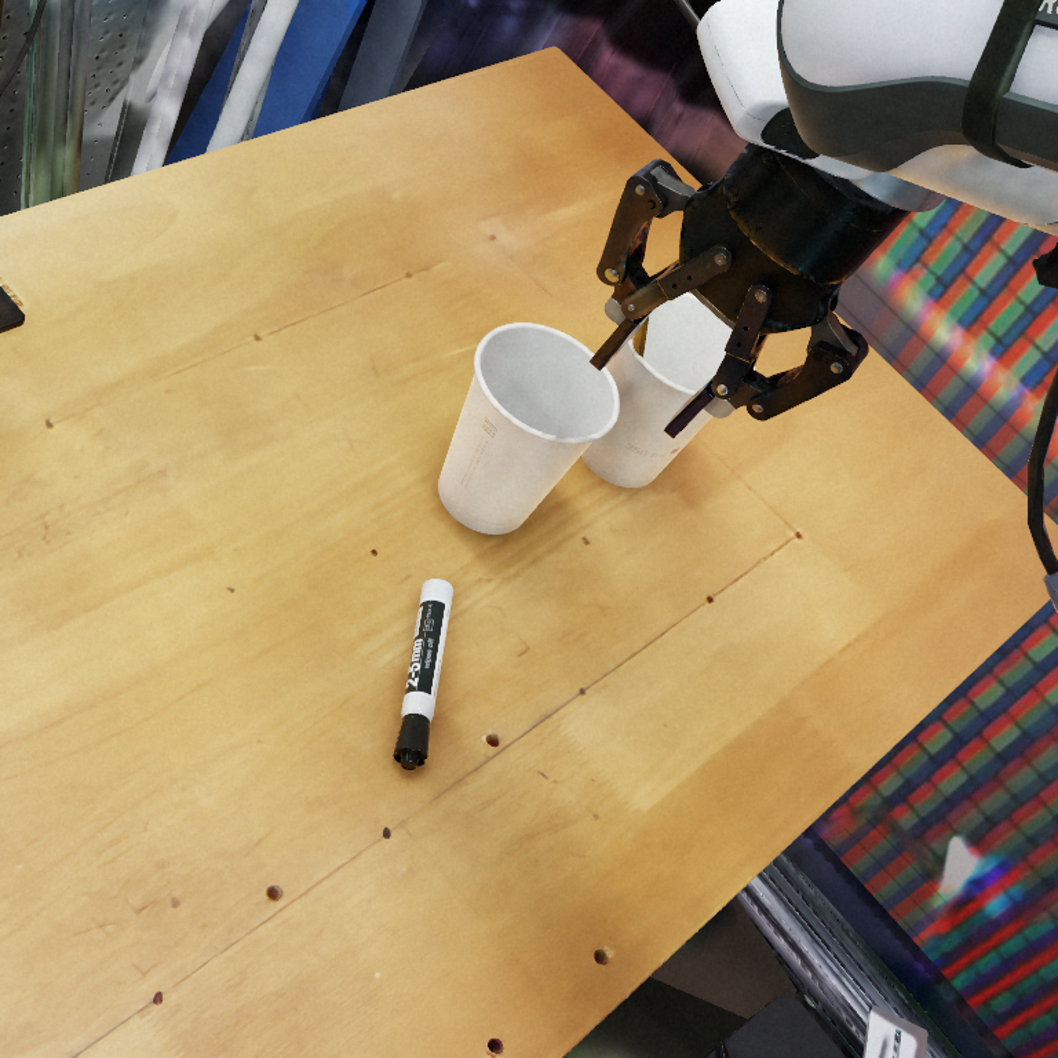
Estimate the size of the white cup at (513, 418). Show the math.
Physical size ≈ 12.7 cm
Endpoints: (440, 497), (583, 345)
Size in pixels = sqrt((583 - 440)^2 + (497 - 345)^2) = 209 px
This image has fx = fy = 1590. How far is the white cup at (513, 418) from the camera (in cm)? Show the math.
Distance = focal length * physical size / size in pixels = 1590 * 12.7 / 209 = 96.6 cm
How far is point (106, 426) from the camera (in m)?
0.913
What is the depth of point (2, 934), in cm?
72.0
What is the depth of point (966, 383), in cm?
146.1
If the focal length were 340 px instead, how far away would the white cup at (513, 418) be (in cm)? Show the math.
Distance = focal length * physical size / size in pixels = 340 * 12.7 / 209 = 20.7 cm
